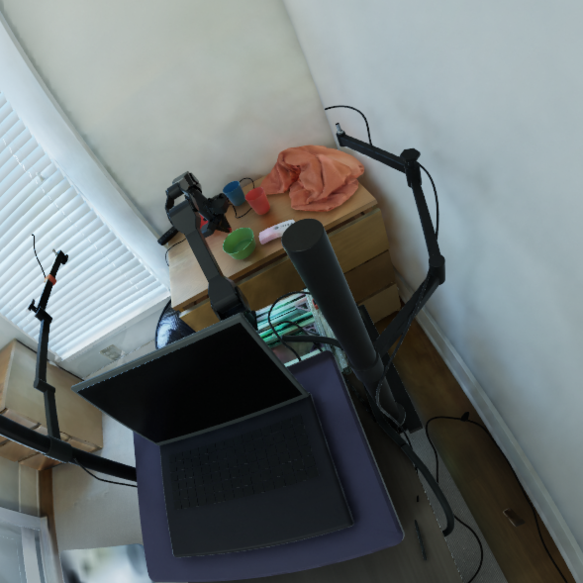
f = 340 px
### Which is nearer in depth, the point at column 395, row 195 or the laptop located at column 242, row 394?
the laptop located at column 242, row 394

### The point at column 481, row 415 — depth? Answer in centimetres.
119.9 centimeters

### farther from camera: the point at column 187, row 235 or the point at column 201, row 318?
the point at column 201, row 318

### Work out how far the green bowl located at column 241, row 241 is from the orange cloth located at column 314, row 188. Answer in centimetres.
32.1 centimeters

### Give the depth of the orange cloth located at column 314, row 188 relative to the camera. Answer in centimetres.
111.3 centimeters

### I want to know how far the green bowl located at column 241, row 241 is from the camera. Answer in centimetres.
119.2 centimeters

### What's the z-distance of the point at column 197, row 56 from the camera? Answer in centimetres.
98.3 centimeters

